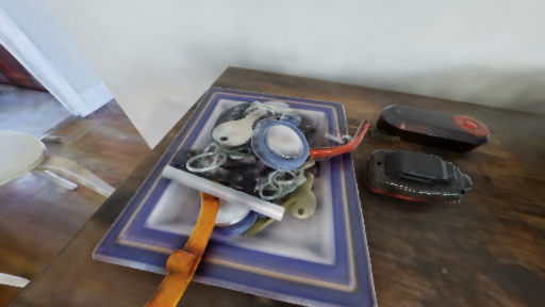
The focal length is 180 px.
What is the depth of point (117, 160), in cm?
106.4
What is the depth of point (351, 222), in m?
0.105
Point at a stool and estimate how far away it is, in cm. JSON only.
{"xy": [16, 148], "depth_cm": 53.5}
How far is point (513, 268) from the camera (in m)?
0.116
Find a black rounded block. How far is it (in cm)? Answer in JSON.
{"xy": [405, 123], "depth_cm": 17.0}
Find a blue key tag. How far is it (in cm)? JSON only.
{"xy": [285, 149], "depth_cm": 10.8}
